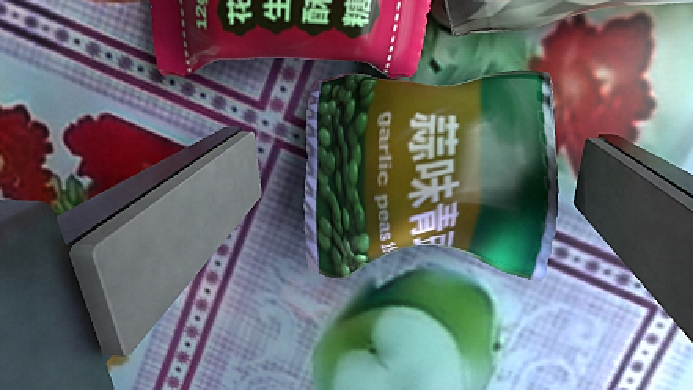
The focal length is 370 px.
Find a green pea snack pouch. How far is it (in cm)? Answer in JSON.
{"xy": [481, 143], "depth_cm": 8.4}
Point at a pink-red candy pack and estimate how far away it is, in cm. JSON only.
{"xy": [387, 5], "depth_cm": 8.5}
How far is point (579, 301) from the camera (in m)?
0.106
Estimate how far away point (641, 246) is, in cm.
6.4
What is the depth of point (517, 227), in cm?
8.7
